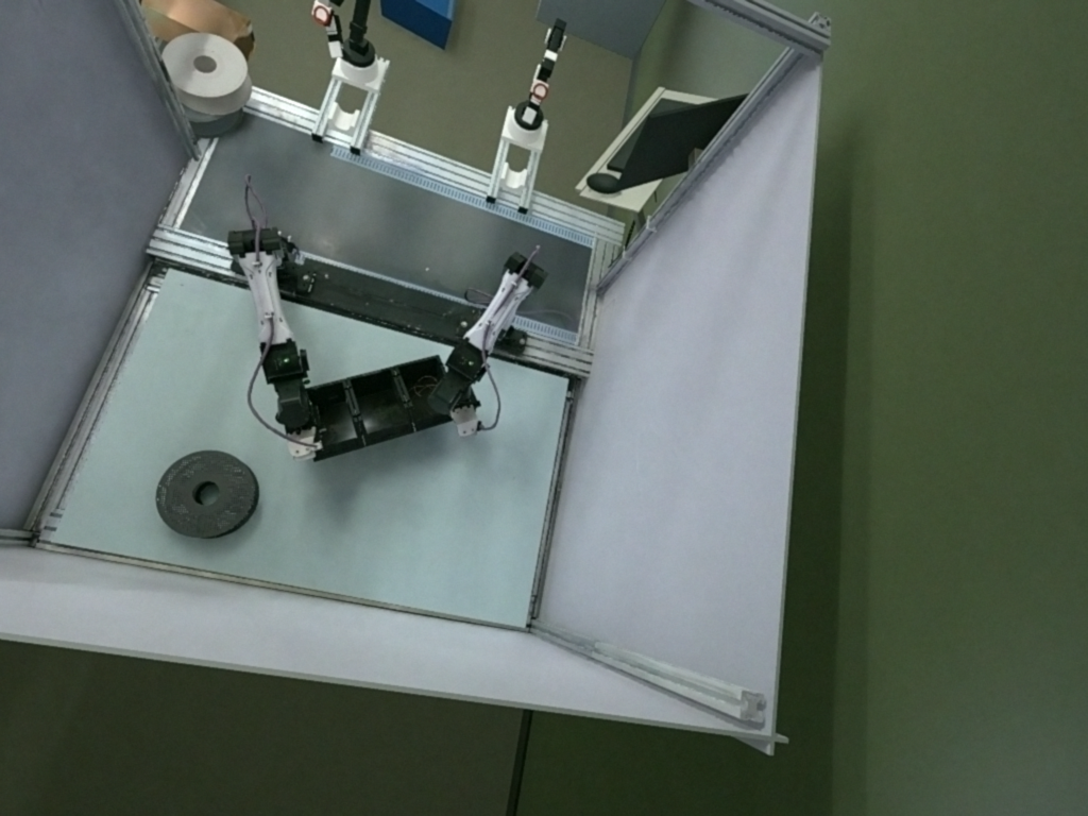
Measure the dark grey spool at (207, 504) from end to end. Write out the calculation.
Physical size ≈ 20.3 cm
Edge pixels: (207, 450), (207, 538)
Apparent size = 538 − 450 = 88 px
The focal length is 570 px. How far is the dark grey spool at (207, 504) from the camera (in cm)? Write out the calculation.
Distance = focal length × physical size / apparent size = 570 × 20.3 / 88 = 131.5 cm
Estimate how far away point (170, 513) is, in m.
1.282
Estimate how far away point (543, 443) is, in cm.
164.1
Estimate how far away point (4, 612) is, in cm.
55.3
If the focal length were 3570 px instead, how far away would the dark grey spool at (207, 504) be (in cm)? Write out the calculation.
Distance = focal length × physical size / apparent size = 3570 × 20.3 / 88 = 823.5 cm
